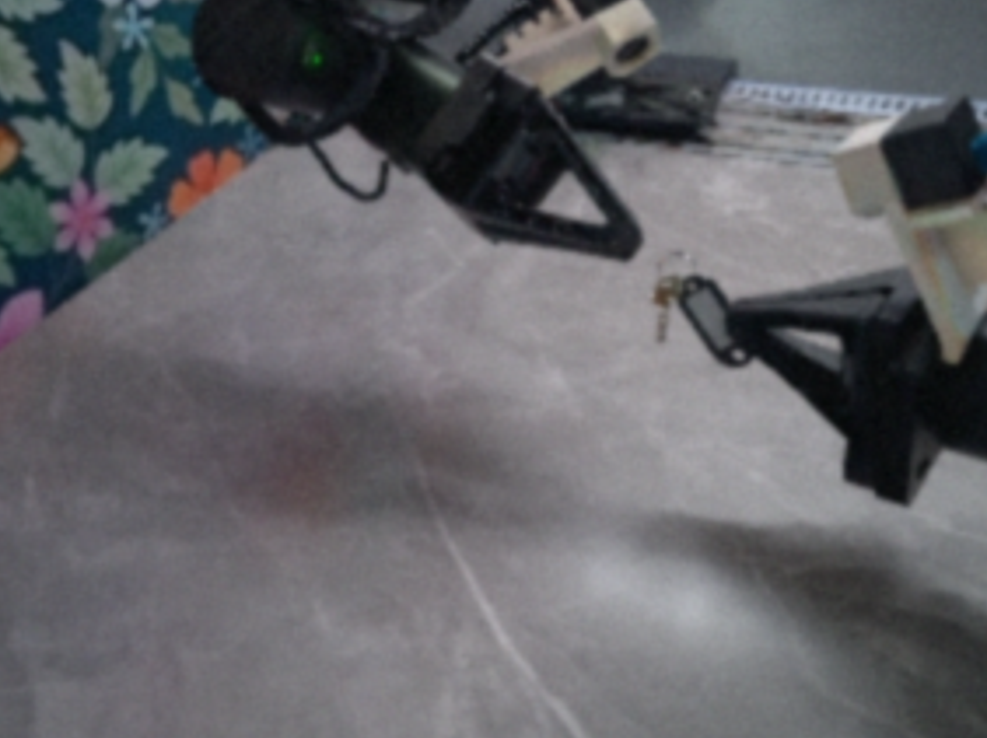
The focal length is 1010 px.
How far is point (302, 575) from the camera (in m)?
0.476
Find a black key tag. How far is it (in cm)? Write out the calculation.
Pixel: (694, 309)
Edge pixels: (658, 285), (739, 366)
Size in pixels = √((739 − 658)² + (366 − 285)²) = 115 px
True size ≈ 5.4 cm
Distance from the camera = focal length × true size / size in pixels = 1010 × 5.4 / 115 = 47.4 cm
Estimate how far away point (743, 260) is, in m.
0.658
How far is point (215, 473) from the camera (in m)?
0.540
